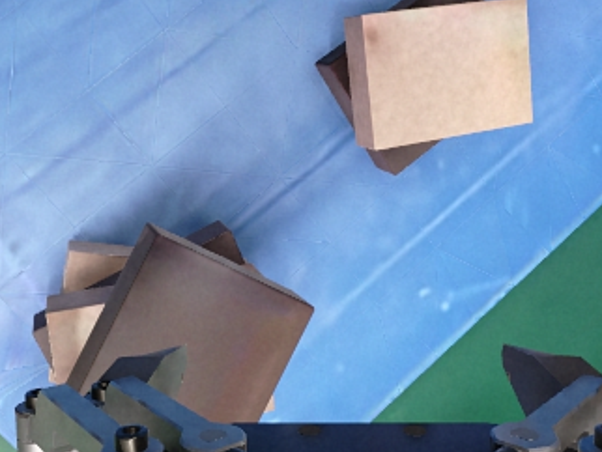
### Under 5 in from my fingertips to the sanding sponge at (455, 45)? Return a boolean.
False

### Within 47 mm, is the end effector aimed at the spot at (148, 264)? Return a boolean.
False

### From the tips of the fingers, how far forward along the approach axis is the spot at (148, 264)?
Approx. 1.8 in

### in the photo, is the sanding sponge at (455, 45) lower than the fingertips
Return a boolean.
False

